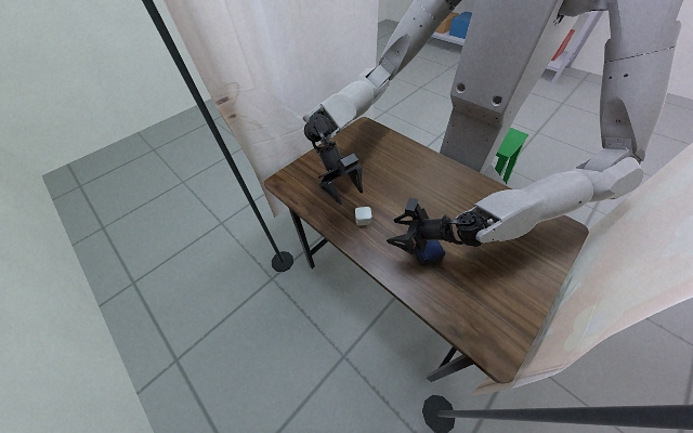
point (x=435, y=431) distance from lens:
111 centimetres
camera range to point (x=145, y=412):
120 centimetres
camera-to-point (x=162, y=209) distance:
193 centimetres
distance point (x=162, y=209) to point (x=435, y=431):
214 centimetres
Distance (point (x=523, y=352), point (x=149, y=344)):
167 centimetres
